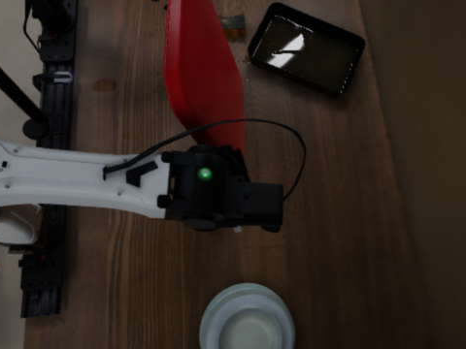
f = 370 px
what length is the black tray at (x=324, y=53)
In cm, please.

about 27.1 cm

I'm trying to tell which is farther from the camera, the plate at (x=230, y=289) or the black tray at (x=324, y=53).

the black tray

